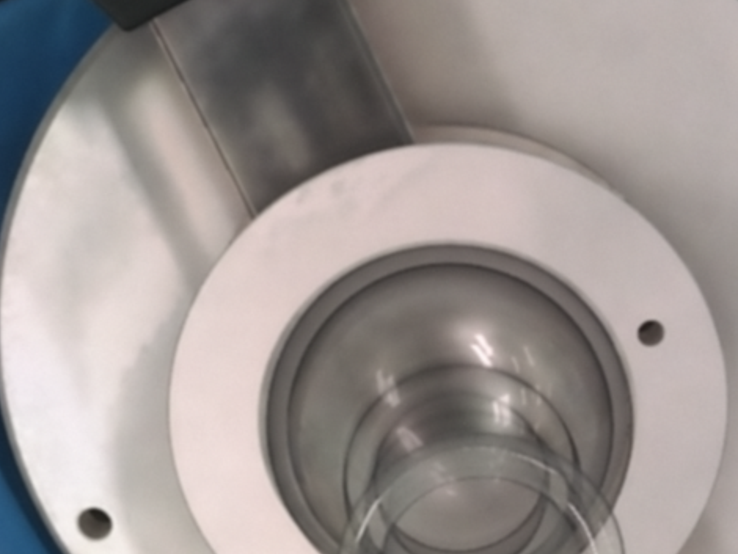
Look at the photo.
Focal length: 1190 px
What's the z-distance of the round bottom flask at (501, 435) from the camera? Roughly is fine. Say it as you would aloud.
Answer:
eleven centimetres
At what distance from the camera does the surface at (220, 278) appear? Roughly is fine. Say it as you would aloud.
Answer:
sixteen centimetres
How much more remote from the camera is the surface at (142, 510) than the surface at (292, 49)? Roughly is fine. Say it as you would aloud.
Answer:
four centimetres
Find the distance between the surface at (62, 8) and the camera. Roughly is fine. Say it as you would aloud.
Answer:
twenty-one centimetres
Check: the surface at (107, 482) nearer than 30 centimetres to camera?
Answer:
yes
